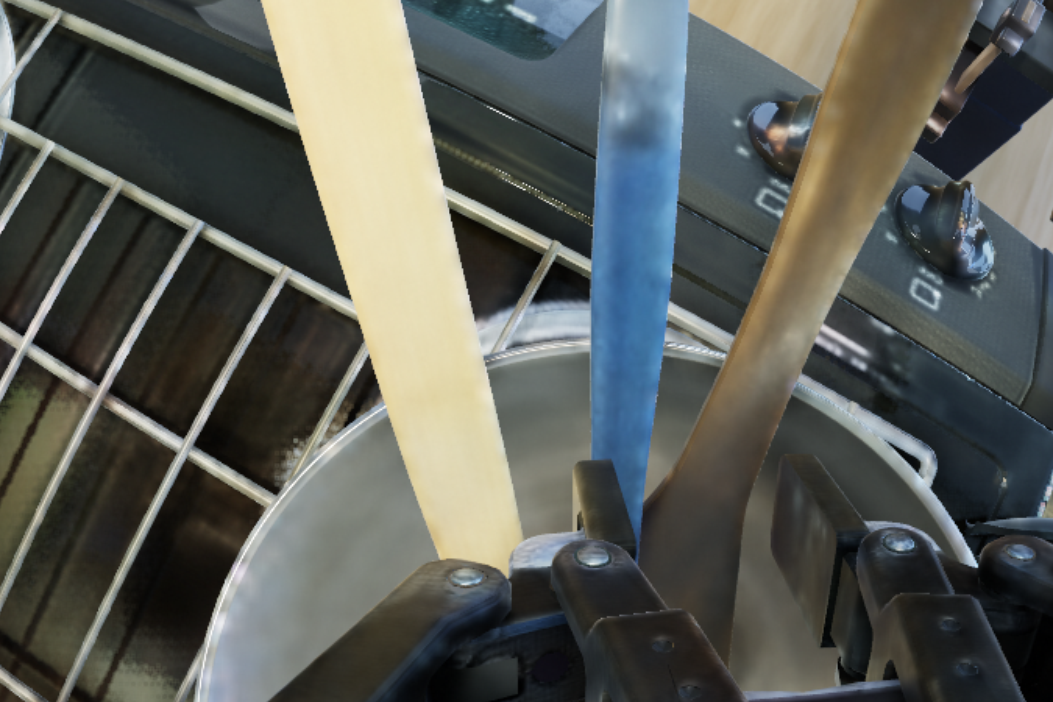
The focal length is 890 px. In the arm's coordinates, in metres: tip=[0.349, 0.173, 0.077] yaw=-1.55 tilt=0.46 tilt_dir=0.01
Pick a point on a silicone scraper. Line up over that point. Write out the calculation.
Silicone scraper: pixel (624, 348)
Where the gripper would land: (659, 503)
Offset right in the image ≈ -0.010 m
Offset up in the image ≈ 0.033 m
Image right, in the arm's axes = (cos(yaw), sin(yaw)) = (cos(-1.55), sin(-1.55)) = (0.021, -1.000)
Image up, in the arm's axes = (-sin(yaw), cos(yaw)) = (1.000, 0.021)
Move = offset right × image right + offset up × image up = -0.010 × (0.021, -1.000) + 0.033 × (1.000, 0.021) = (0.033, 0.011) m
New position = tip + move = (0.349, 0.173) + (0.033, 0.011) = (0.382, 0.184) m
Length of the move = √(0.033² + 0.011²) = 0.035 m
Lined up already (within 0.02 m)? 0.035 ≥ 0.02, so no
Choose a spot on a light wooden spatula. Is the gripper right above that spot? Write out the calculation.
Light wooden spatula: pixel (445, 384)
Where the gripper would land: (659, 503)
Offset right in the image ≈ -0.049 m
Offset up in the image ≈ 0.026 m
Image right, in the arm's axes = (cos(yaw), sin(yaw)) = (cos(-1.55), sin(-1.55)) = (0.021, -1.000)
Image up, in the arm's axes = (-sin(yaw), cos(yaw)) = (1.000, 0.021)
Move = offset right × image right + offset up × image up = -0.049 × (0.021, -1.000) + 0.026 × (1.000, 0.021) = (0.025, 0.050) m
New position = tip + move = (0.349, 0.173) + (0.025, 0.050) = (0.374, 0.223) m
Length of the move = √(0.025² + 0.050²) = 0.056 m
Lined up (within 0.02 m)? 0.056 ≥ 0.02, so no
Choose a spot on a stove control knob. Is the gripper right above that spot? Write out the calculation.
Stove control knob: pixel (949, 228)
Where the gripper would land: (659, 503)
Offset right in the image ≈ 0.152 m
Offset up in the image ≈ 0.116 m
Image right, in the arm's axes = (cos(yaw), sin(yaw)) = (cos(-1.55), sin(-1.55)) = (0.021, -1.000)
Image up, in the arm's axes = (-sin(yaw), cos(yaw)) = (1.000, 0.021)
Move = offset right × image right + offset up × image up = 0.152 × (0.021, -1.000) + 0.116 × (1.000, 0.021) = (0.119, -0.150) m
New position = tip + move = (0.349, 0.173) + (0.119, -0.150) = (0.468, 0.023) m
Length of the move = √(0.119² + (-0.150)²) = 0.191 m
Lined up (within 0.02 m)? 0.191 ≥ 0.02, so no
